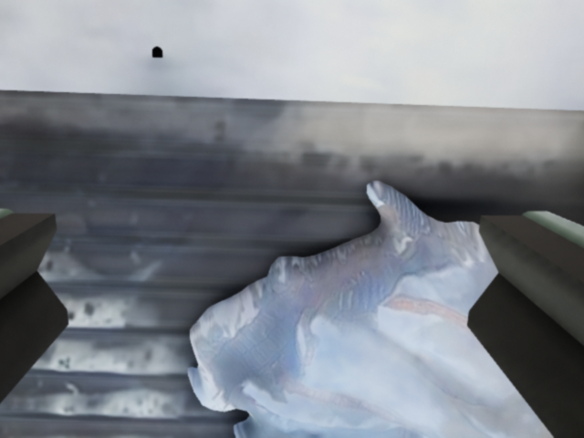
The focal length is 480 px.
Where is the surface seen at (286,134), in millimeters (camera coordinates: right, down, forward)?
(-2, -36, 206)

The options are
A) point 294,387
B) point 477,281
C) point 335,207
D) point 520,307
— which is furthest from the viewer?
point 335,207

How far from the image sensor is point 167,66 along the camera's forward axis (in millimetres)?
199

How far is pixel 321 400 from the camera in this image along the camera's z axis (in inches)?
7.53

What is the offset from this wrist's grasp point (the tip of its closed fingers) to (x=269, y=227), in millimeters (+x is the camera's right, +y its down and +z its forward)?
(-5, -2, 111)

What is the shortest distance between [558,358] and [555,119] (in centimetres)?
17.7

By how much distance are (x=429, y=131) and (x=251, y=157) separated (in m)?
0.078

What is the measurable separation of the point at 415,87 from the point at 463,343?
0.106 m

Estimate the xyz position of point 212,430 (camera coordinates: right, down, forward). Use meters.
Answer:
(-0.036, 0.096, 0.217)

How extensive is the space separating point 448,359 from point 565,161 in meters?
0.103

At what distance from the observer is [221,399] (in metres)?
0.191

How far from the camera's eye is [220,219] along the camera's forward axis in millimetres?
209

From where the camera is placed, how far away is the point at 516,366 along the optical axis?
2.83 inches

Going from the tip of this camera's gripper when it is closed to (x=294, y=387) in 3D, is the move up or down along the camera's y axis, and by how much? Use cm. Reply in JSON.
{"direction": "down", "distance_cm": 6.1}

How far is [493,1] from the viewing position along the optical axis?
194 mm

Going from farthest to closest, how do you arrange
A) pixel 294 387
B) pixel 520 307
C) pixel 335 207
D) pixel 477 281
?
pixel 335 207, pixel 294 387, pixel 477 281, pixel 520 307

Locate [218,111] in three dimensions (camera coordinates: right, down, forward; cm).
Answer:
(-3.2, -4.6, 20.6)

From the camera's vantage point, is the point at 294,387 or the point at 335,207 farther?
the point at 335,207

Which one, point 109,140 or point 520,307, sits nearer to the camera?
point 520,307

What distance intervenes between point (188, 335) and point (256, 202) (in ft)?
0.219

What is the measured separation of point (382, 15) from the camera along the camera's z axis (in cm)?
19.5

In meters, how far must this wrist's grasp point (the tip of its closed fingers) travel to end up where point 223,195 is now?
0.113

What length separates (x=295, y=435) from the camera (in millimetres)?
193

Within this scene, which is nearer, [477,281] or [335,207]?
[477,281]

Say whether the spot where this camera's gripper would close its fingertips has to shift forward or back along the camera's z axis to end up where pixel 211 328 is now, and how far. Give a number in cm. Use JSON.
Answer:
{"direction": "forward", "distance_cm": 10.0}

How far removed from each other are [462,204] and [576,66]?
73 mm

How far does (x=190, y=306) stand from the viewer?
21.1 cm
